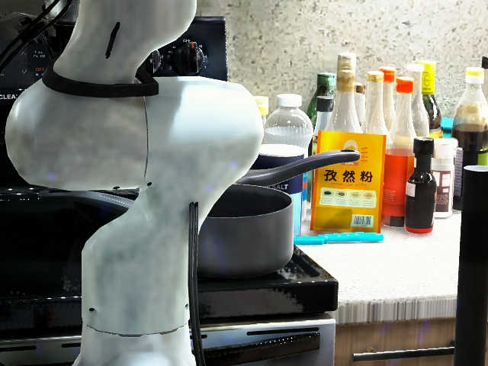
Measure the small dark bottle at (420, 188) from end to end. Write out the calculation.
Real size ≈ 13.0 cm
Edge pixels: (418, 233), (423, 154)
Size in the image = sqrt((423 - 418)^2 + (233 - 154)^2) = 79 px
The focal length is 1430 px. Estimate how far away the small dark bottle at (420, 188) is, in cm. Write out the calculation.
Distance = focal length * real size / size in the image = 1430 * 13.0 / 79 = 235.3 cm
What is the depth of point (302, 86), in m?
2.535
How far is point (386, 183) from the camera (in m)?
2.366
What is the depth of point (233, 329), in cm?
183.6
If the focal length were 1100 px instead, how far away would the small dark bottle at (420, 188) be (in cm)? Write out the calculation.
Distance = focal length * real size / size in the image = 1100 * 13.0 / 79 = 181.0 cm
